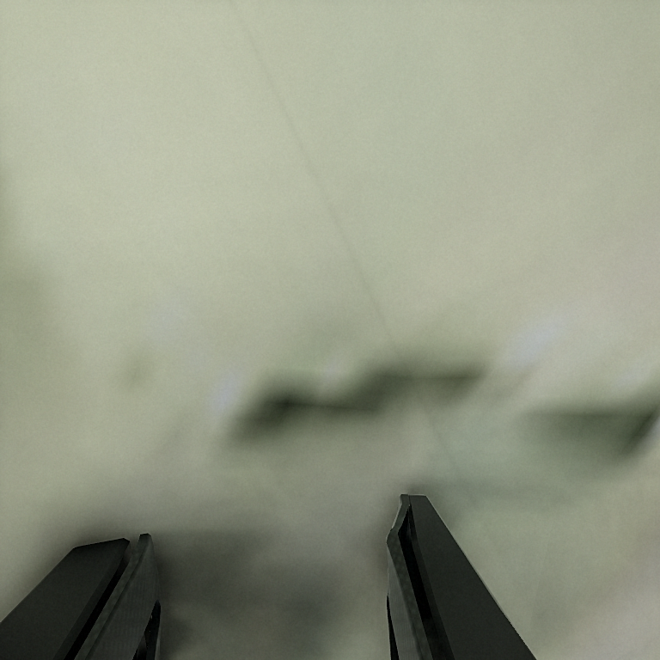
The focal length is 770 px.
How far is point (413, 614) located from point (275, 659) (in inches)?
1.58

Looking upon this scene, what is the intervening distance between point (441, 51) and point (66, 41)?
0.031 m

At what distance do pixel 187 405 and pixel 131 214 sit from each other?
2.2 cm

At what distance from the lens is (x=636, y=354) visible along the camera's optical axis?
3.50 inches

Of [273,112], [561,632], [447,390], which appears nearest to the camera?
[273,112]

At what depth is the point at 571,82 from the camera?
2.62 inches

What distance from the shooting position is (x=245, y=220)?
75 mm

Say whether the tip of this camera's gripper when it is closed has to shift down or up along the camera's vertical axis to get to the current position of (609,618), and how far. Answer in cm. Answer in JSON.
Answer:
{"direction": "down", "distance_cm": 1.8}

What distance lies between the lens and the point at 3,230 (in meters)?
0.066

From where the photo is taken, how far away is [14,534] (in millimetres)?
80

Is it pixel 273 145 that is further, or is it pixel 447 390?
pixel 447 390

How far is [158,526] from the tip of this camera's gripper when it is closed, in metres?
0.019

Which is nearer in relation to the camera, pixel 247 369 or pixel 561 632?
pixel 247 369

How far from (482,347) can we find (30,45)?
5.5 centimetres

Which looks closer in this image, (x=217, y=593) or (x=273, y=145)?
(x=273, y=145)

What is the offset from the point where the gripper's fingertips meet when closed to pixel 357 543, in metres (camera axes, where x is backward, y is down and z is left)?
(0.000, -0.001, -0.010)

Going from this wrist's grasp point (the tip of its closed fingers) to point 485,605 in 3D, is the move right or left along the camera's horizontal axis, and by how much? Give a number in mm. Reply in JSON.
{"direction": "right", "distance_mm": 21}

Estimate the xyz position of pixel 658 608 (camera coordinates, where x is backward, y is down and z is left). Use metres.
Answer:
(-0.131, 0.048, -0.056)

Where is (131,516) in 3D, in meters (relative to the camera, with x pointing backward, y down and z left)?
(-0.085, 0.021, 0.022)

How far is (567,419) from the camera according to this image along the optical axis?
95 mm

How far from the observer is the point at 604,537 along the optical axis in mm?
110

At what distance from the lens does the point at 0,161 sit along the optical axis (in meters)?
0.064

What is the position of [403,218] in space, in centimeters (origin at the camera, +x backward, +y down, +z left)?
(-7.8, -1.1, -0.7)

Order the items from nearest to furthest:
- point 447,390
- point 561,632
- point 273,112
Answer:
point 273,112 → point 447,390 → point 561,632

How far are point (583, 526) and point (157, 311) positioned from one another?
2.69 inches

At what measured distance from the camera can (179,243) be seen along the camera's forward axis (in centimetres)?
7.3

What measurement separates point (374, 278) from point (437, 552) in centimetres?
3.0
